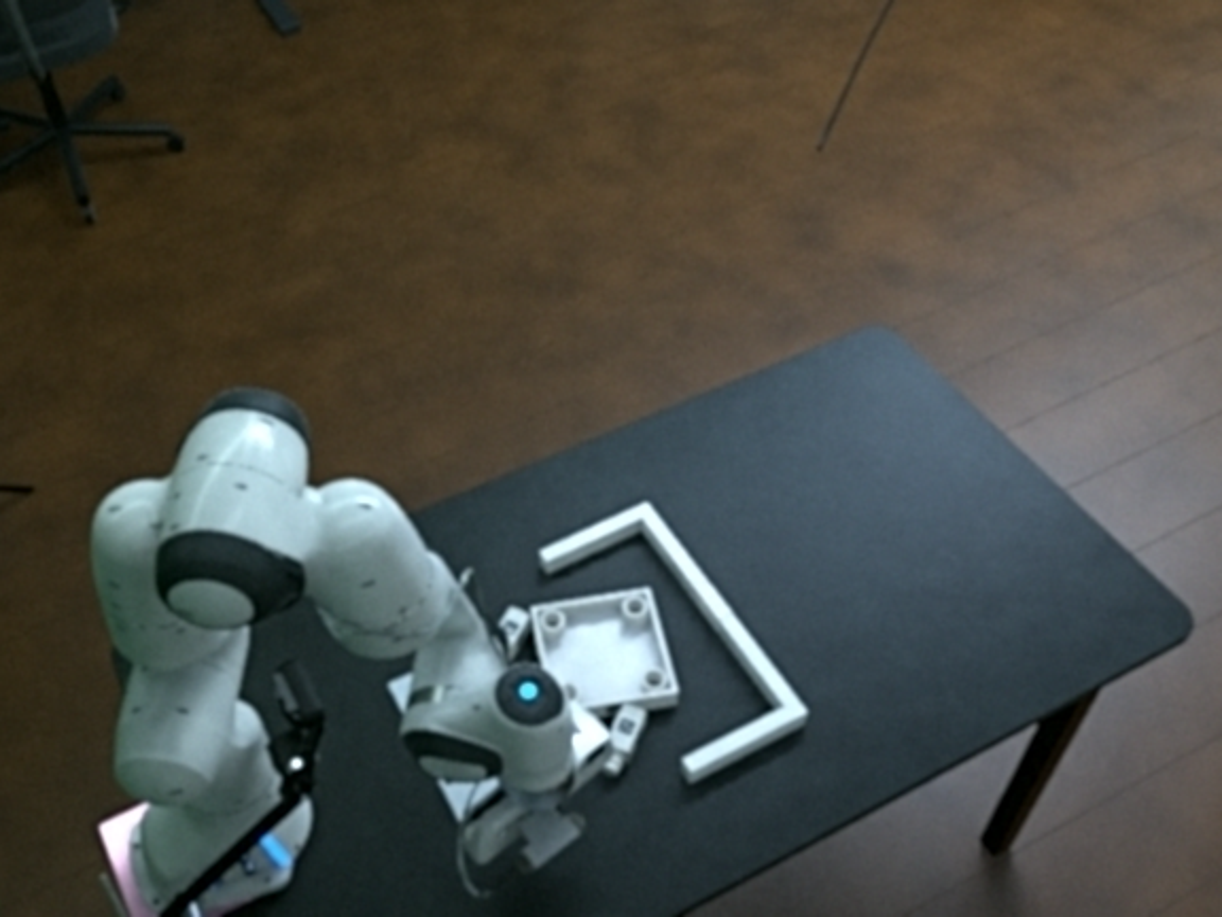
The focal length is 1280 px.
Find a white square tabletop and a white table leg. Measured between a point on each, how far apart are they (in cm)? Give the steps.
White square tabletop: pixel (588, 637), depth ≈ 171.6 cm
White table leg: pixel (629, 735), depth ≈ 159.2 cm
Offset in the image plane ≈ 11.1 cm
Depth offset = 171.6 - 159.2 = 12.4 cm
Distance = √(offset in the image plane² + depth offset²) = √(11.1² + 12.4²) = 16.6 cm
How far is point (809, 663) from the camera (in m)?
1.671
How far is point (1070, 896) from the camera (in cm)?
217.2
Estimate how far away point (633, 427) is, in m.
1.959
